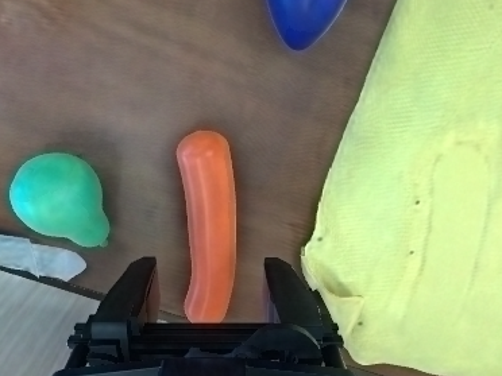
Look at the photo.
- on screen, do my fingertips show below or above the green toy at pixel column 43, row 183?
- Below.
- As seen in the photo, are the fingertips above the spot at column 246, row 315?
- Yes.
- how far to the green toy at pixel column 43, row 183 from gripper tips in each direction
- Left 7.3 cm, up 4.3 cm, forward 0.9 cm.
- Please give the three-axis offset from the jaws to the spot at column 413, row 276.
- Right 11.8 cm, down 2.8 cm, forward 4.2 cm.
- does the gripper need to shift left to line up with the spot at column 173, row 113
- Yes.
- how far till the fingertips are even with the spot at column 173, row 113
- 4.6 cm.
